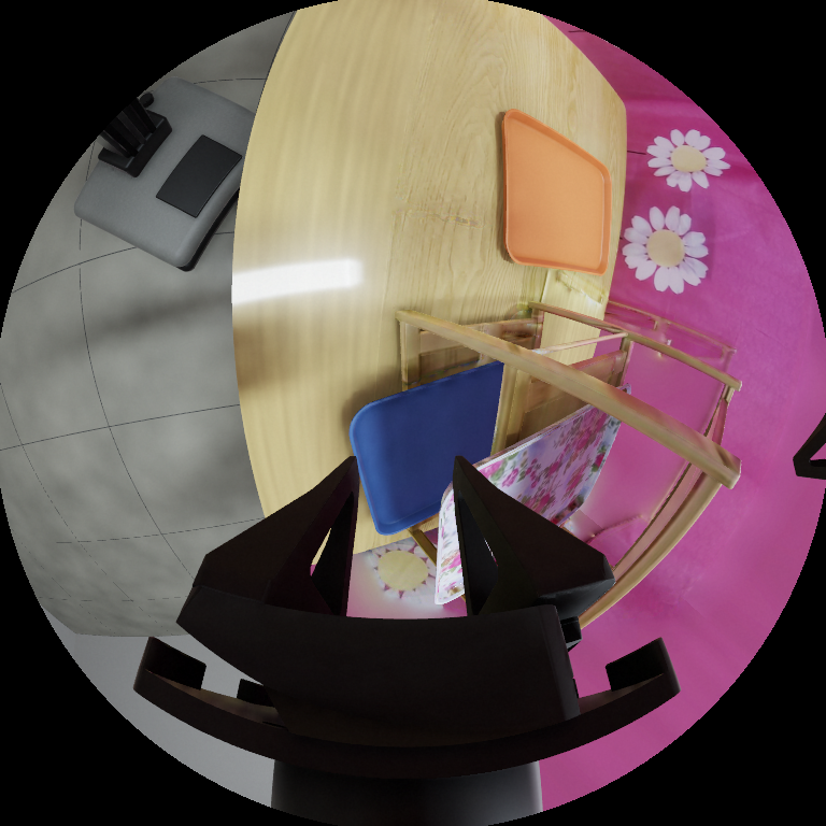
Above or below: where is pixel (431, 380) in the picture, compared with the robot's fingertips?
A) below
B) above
B
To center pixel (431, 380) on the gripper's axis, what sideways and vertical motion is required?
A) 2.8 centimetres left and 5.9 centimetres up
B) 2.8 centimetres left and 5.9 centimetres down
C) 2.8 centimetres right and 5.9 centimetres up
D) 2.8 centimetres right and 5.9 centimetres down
D
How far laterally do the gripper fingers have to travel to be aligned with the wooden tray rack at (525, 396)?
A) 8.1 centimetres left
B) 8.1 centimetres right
B
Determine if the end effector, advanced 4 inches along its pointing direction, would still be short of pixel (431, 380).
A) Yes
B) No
A
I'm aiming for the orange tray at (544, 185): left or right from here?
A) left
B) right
B
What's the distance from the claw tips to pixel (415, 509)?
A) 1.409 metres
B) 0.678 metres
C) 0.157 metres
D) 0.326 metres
D
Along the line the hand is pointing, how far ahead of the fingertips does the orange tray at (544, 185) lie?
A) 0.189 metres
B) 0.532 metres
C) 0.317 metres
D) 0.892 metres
C
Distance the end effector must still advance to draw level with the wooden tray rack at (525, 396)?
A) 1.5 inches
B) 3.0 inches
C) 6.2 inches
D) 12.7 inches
B
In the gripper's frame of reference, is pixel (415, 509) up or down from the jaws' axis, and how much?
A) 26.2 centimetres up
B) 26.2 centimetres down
B
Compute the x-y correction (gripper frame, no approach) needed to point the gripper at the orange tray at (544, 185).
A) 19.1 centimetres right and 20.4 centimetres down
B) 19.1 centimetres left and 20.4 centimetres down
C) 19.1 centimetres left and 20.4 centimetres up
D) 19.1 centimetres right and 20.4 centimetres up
D
